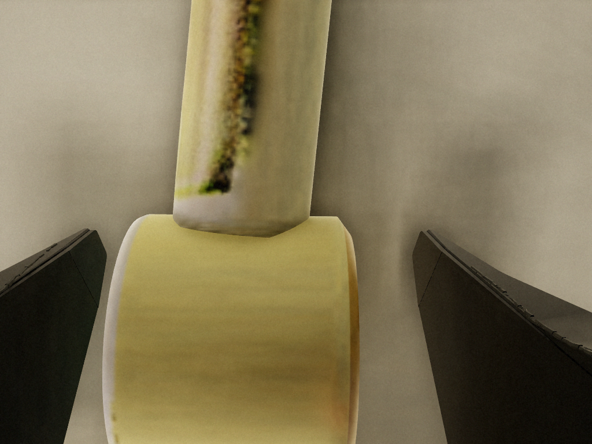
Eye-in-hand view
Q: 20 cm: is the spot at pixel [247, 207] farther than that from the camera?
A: No.
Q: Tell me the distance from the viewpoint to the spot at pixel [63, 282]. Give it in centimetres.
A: 12.3 cm.
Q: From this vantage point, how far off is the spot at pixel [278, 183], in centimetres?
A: 12.7 cm.
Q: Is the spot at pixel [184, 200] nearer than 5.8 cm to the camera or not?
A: No.
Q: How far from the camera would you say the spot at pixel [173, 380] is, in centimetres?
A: 11.4 cm.
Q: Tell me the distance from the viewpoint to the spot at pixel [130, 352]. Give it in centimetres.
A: 11.4 cm.
